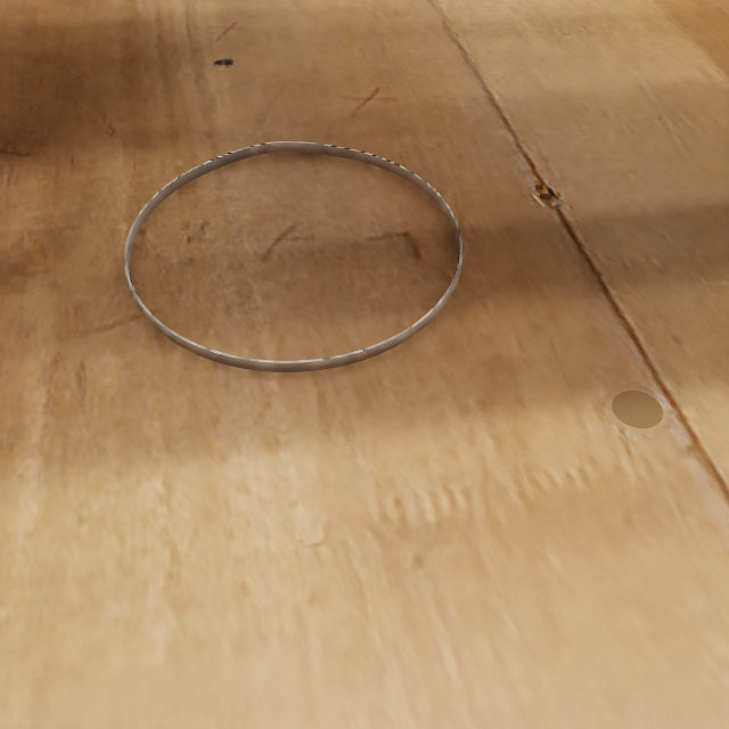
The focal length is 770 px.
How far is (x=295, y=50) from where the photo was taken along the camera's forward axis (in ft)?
0.81

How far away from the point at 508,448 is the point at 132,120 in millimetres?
146

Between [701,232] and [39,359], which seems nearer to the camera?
[39,359]

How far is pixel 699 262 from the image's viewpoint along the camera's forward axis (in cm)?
18.1

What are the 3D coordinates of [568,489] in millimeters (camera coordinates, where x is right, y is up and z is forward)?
(37, -23, 139)

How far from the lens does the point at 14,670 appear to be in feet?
0.38

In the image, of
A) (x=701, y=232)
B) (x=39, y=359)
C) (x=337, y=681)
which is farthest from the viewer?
(x=701, y=232)

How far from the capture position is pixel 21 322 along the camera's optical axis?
0.17 meters

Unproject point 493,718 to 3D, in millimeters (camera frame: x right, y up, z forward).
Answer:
(19, -52, 113)

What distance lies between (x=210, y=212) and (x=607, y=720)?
14.1 cm

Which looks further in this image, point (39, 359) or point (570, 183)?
point (570, 183)

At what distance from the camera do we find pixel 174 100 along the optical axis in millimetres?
225

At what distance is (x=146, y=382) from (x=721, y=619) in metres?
0.11

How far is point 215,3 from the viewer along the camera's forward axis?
0.27 meters

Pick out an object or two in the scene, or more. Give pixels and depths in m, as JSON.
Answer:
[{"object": "thin ring", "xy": [297, 365], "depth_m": 0.155}]

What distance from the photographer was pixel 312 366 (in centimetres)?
15.6

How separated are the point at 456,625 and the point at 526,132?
146 millimetres

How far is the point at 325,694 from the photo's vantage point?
115 millimetres
